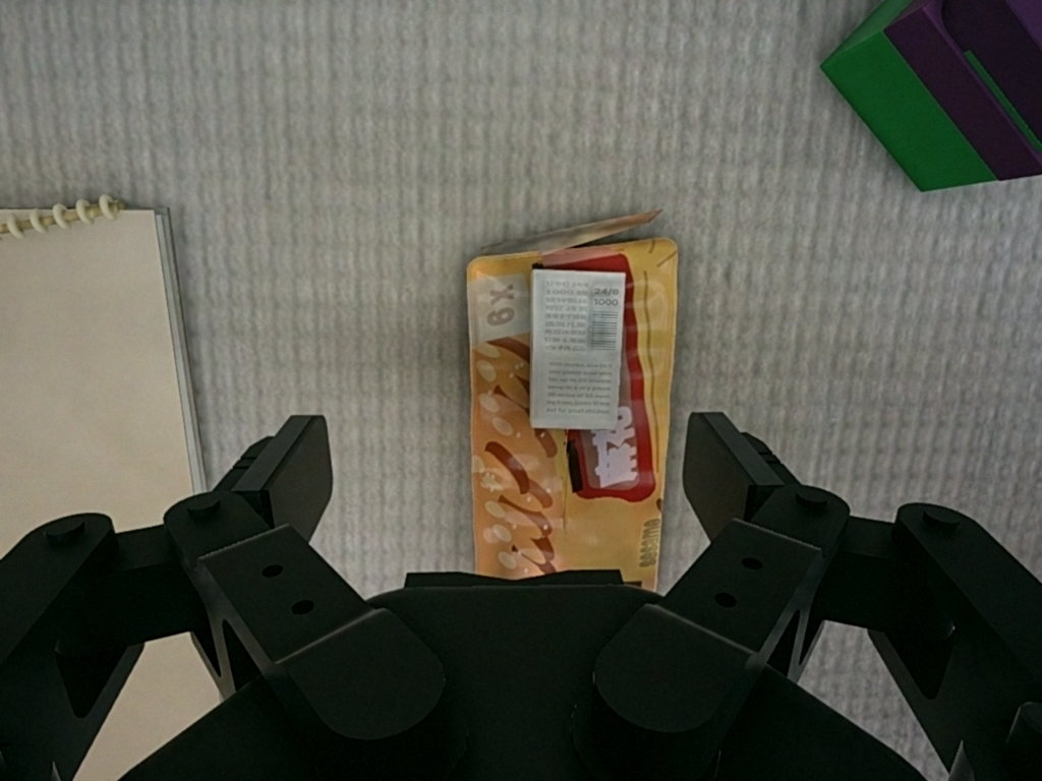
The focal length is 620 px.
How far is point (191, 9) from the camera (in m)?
0.213
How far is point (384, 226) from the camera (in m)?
0.232
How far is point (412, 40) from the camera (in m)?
0.219
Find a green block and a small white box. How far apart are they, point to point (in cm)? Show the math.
Green block: at (930, 149), depth ≈ 21.4 cm
Small white box: at (562, 312), depth ≈ 20.6 cm
Gap across the image ≈ 14.1 cm
Depth gap = 21.4 − 20.6 = 0.8 cm
Total distance = √(gap across the image² + depth gap²) = √(14.1² + 0.8²) = 14.1 cm
